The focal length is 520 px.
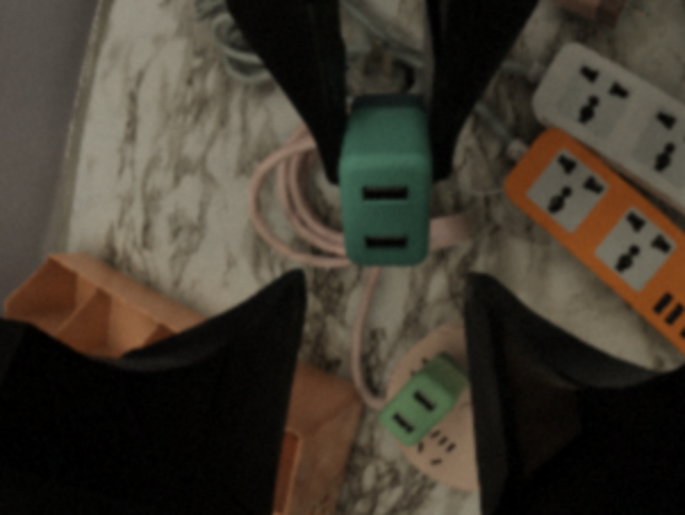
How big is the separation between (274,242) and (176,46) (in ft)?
0.713

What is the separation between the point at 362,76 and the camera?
0.986 feet

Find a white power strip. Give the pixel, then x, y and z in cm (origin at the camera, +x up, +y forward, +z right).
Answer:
[629, 128], at (6.7, 24.4, 15.3)

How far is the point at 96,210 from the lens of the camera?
1.557 feet

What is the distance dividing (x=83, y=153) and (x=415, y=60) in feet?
1.179

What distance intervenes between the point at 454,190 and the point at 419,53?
0.092 m

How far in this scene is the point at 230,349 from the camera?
0.089m

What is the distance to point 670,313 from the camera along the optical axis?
249mm

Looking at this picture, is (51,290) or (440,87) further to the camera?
(51,290)

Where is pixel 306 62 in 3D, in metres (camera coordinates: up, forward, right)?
(0.052, 0.135, -0.010)

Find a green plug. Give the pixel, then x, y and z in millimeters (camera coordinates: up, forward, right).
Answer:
[422,404], at (-76, 262, 40)

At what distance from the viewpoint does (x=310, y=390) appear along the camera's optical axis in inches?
13.24

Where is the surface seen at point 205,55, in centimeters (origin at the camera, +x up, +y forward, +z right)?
(16.4, 40.2, -11.6)

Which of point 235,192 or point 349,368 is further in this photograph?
point 235,192

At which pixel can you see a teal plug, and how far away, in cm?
(383, 213), 15.1 cm

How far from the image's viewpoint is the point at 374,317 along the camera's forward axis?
35.3 centimetres

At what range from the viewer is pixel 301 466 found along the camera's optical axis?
29.0 cm

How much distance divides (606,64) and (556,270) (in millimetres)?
125

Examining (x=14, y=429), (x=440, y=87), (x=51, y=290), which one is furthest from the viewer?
(x=51, y=290)

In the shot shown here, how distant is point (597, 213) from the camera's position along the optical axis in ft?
0.841
